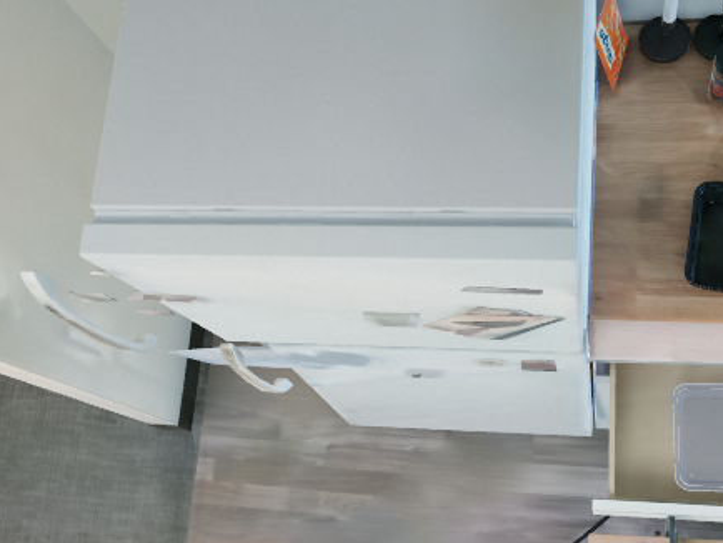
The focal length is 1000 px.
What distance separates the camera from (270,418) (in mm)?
3025

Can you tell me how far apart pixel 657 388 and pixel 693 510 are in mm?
289

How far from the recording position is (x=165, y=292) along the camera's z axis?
1.540m

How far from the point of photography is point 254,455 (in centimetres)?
300.2

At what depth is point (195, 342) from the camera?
309.1 cm

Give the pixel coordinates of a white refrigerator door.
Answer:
(344, 378)

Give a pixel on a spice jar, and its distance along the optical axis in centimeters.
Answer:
(720,94), 198.2 centimeters

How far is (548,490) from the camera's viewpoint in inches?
109.44

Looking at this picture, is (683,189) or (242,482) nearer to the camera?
(683,189)

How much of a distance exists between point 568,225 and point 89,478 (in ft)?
7.442

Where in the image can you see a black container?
(722, 229)

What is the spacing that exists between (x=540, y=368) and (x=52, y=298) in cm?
86.8

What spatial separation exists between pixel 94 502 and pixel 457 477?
3.696 feet

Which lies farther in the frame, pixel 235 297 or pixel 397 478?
pixel 397 478

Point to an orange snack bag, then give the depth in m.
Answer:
(612, 32), 1.989 m

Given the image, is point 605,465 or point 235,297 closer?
point 235,297

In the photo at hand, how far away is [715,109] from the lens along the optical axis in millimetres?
2043

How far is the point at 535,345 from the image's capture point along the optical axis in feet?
5.492

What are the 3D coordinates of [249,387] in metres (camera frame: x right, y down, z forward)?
(-0.345, 0.356, 3.071)

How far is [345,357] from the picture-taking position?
1884 mm

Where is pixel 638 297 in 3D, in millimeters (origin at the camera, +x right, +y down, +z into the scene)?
(544, 51, 1963)
